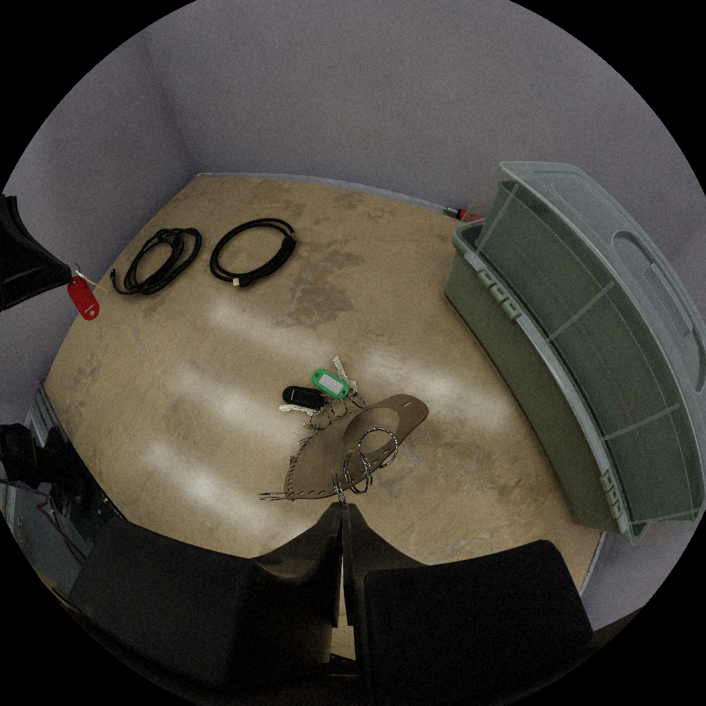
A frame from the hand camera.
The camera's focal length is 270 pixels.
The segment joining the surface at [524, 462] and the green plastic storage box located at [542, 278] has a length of 22.2 centimeters.
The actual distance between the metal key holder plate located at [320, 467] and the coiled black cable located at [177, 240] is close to 51.4 centimeters.
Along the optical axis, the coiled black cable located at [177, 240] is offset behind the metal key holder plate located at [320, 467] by 25.0 centimeters.
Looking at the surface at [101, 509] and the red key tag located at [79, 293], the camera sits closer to the red key tag located at [79, 293].
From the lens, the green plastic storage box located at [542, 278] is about 17.9 centimeters away.
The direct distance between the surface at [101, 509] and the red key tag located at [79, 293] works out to 34.2 centimeters.
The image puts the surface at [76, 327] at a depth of 37.3 centimeters.
